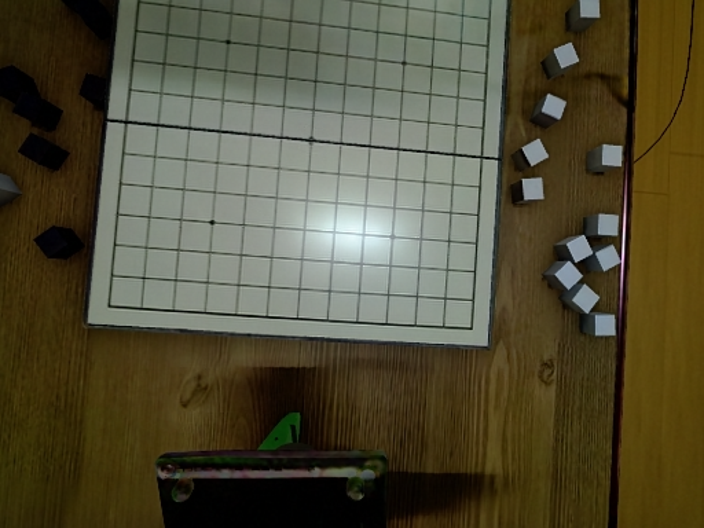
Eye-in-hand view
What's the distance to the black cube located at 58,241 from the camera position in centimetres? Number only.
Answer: 14.4
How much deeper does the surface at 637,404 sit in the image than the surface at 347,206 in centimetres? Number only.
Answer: 82.1
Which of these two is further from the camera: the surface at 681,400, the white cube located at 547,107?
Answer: surface at 681,400
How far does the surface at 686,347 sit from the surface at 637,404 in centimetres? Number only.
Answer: 24.5
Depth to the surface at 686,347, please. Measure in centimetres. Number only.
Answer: 98.7
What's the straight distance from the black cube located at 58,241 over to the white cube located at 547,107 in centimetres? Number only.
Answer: 24.8
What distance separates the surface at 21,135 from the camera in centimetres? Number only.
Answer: 15.4
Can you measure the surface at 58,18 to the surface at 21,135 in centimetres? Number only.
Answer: 6.2
